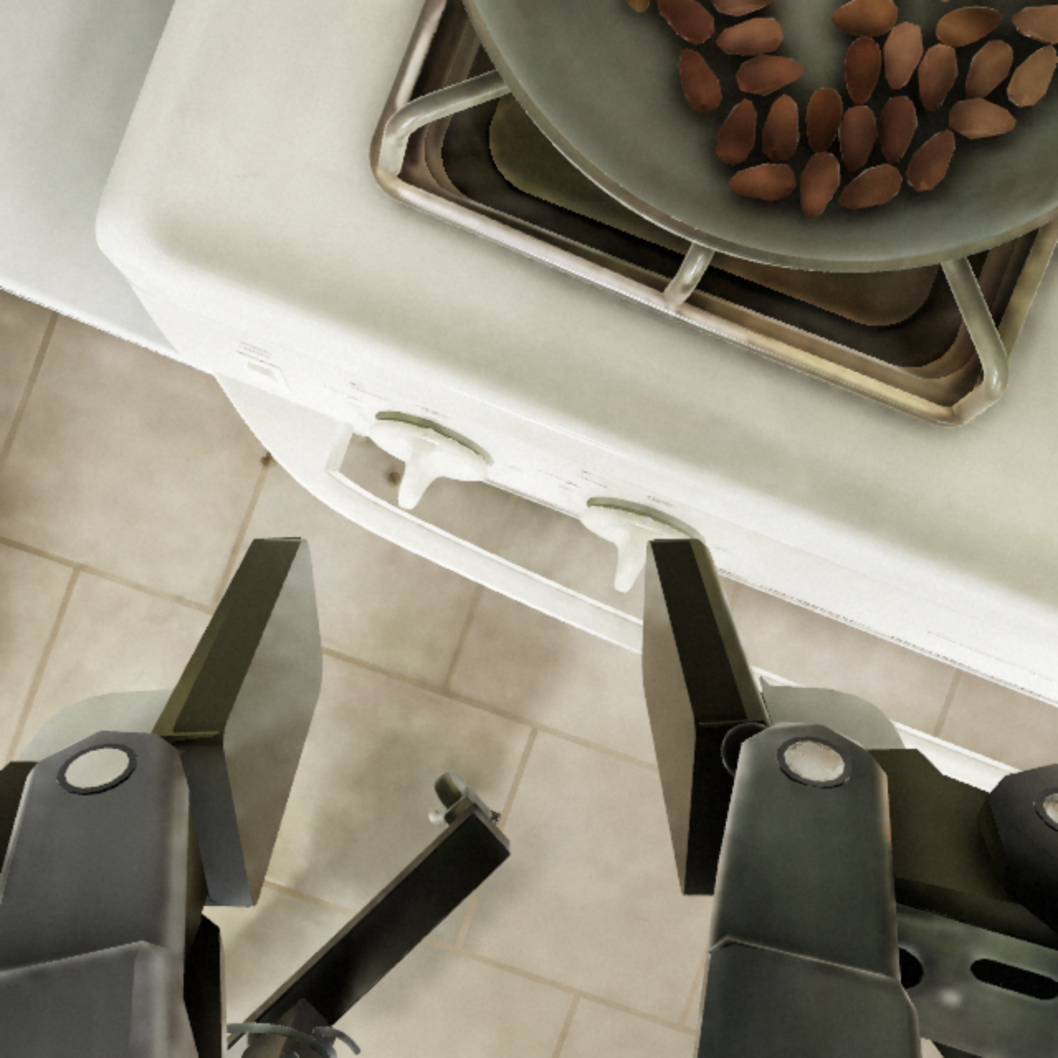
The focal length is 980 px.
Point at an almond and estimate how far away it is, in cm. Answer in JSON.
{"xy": [880, 20], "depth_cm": 27.6}
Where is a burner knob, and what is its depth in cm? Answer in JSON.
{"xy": [445, 452], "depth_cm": 36.7}
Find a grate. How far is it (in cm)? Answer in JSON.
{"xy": [460, 95], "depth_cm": 28.2}
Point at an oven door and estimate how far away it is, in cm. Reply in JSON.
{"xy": [308, 445], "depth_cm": 44.4}
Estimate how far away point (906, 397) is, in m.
0.319
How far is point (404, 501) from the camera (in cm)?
37.7
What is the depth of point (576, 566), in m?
1.241
